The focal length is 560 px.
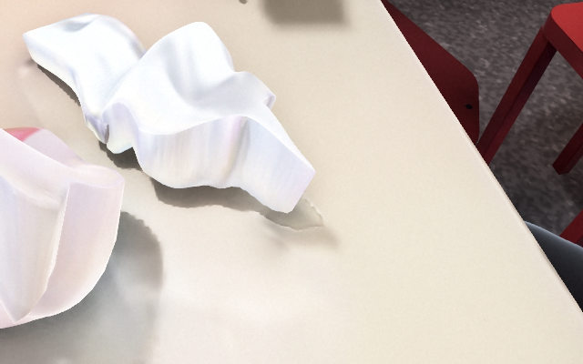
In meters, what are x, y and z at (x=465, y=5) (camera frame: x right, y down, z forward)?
(0.506, -0.517, 1.643)

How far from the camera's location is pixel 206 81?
0.491ft

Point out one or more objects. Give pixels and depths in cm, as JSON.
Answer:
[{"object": "crumpled white wrapper", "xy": [181, 102], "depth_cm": 13.8}]

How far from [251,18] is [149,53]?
6.3cm

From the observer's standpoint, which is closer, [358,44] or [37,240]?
[37,240]

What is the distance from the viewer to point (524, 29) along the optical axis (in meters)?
1.598

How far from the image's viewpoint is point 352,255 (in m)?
0.146

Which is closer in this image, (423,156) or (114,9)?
(423,156)

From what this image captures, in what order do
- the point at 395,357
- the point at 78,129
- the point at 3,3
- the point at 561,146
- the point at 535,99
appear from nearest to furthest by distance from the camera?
the point at 395,357
the point at 78,129
the point at 3,3
the point at 561,146
the point at 535,99

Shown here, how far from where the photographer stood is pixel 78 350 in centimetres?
12.3

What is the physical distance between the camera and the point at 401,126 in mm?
177

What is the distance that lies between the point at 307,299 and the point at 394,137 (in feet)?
0.206

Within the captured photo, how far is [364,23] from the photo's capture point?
208mm

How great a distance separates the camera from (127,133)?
139 millimetres

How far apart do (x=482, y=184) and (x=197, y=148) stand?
85 millimetres

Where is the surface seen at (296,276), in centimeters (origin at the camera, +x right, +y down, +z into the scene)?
(0.1, 2.3, 14.0)

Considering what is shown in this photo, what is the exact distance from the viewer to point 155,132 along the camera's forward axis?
0.421 ft

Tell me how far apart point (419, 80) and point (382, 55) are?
1.7cm
